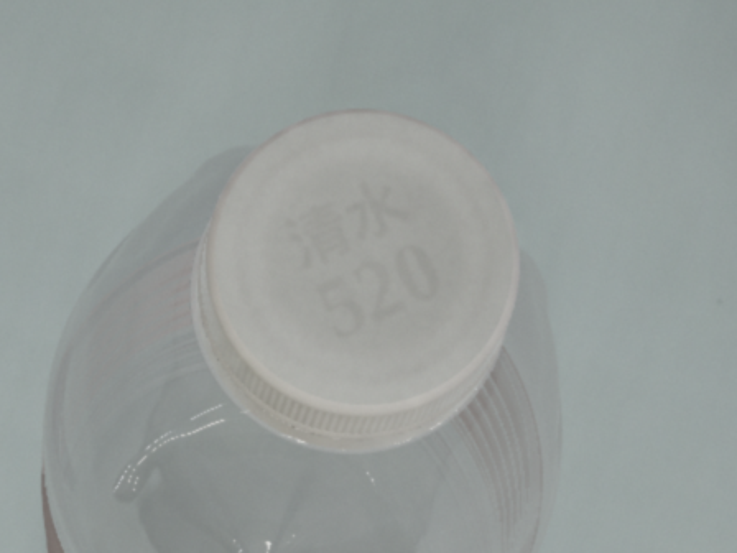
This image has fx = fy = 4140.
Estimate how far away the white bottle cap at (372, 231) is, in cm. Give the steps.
Real size ≈ 3.5 cm
Edges: (303, 440), (411, 116)
Size in pixels = sqrt((411 - 303)^2 + (440 - 116)^2) = 342 px
Depth = focal length * real size / size in pixels = 4140 * 3.5 / 342 = 42.4 cm
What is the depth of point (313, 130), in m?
0.41
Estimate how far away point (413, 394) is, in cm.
41.0
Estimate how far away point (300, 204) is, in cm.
41.3
